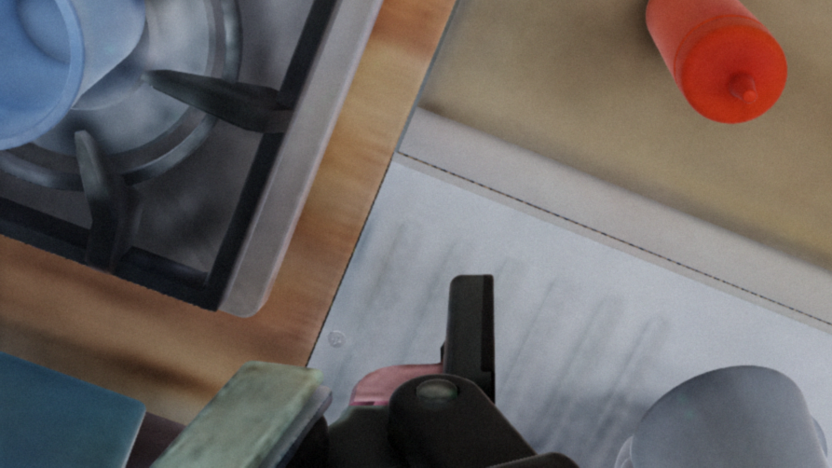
Question: The spot at pixel (526, 339): nearer than 0.096 metres to the end effector's fingertips? Return a boolean.
Answer: false

Question: Determine the lateral and vertical displacement of the end effector required to align it with the red bottle in the gripper's frame. Measure in m. Roughly is fine.
Answer: right by 0.04 metres; up by 0.02 metres

Question: Guess how far the red bottle is from the lens. Measure in m. Roughly is fine.
Answer: around 0.33 metres

